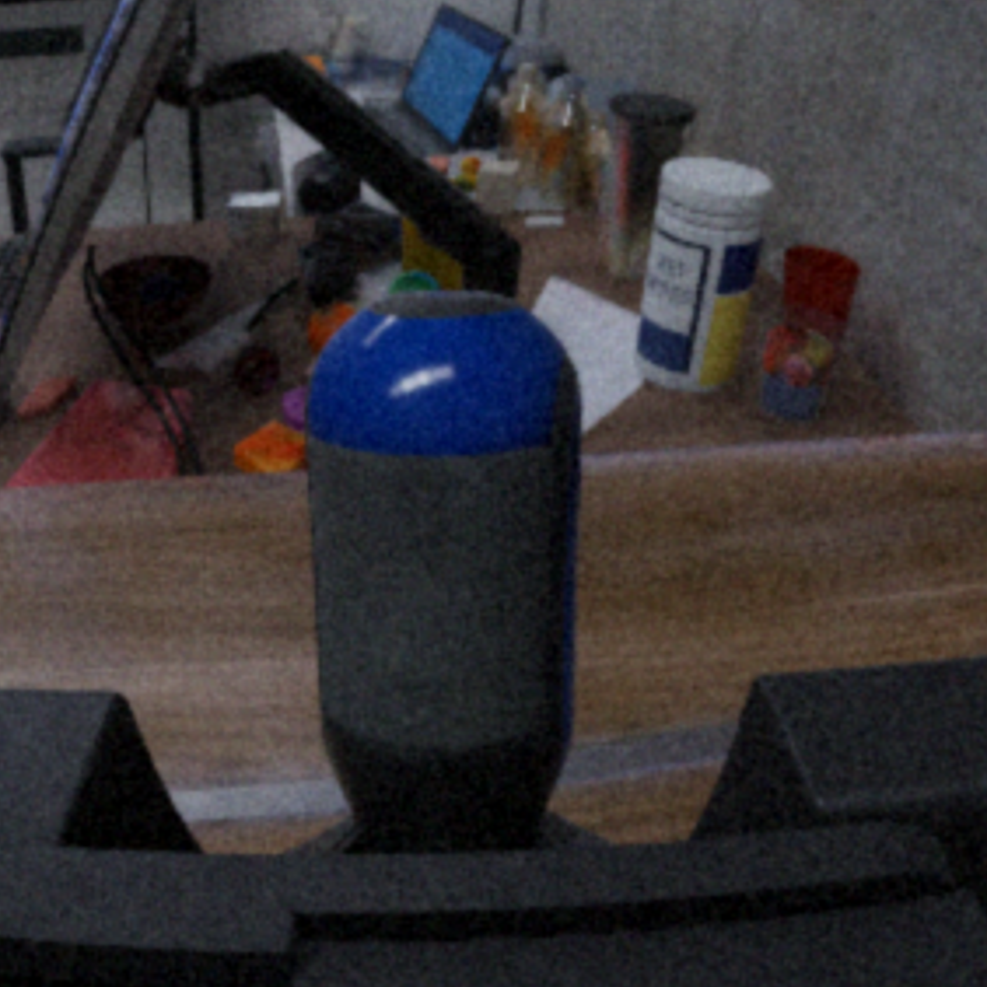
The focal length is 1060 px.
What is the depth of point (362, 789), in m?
0.130
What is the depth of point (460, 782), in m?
0.124
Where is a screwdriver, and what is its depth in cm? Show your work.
Location: (474, 582)
Edges: (315, 572), (576, 572)
Span in the image = 576 - 315 = 261 px
Physical span ≈ 3.1 cm
Distance = focal length × physical span / span in the image = 1060 × 3.1 / 261 = 12.6 cm
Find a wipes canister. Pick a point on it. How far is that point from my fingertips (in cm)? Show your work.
Where the fingertips would meet: pixel (443, 833), depth ≈ 15.9 cm
Wipes canister: pixel (673, 334), depth ≈ 99.3 cm
Ahead = object depth - fingertip depth = 99.3 - 15.9 = 83.4 cm
Right of the fingertips ≈ 20.7 cm
Down from the fingertips ≈ -18.5 cm
Distance = √(ahead² + right² + down²) = √(83.4² + 20.7² + (-18.5)²) = 87.9 cm
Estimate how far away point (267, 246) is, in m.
1.268
